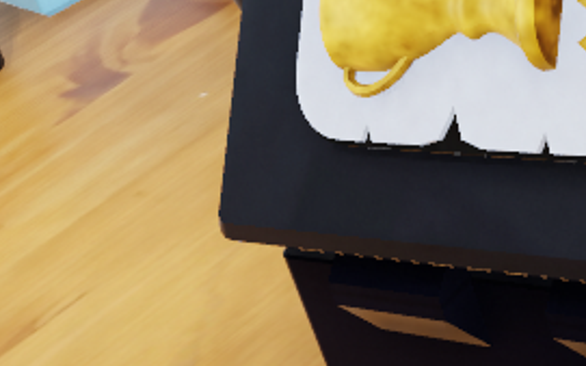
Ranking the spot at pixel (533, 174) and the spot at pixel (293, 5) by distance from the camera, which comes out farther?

the spot at pixel (293, 5)

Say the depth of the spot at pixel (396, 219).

25.5 centimeters

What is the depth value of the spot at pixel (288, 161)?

27.5 centimeters

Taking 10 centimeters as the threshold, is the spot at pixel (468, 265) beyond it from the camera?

yes

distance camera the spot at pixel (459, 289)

26.5 centimeters

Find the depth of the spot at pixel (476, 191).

24.4 centimeters

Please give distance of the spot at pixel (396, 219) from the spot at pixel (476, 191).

1.7 centimeters

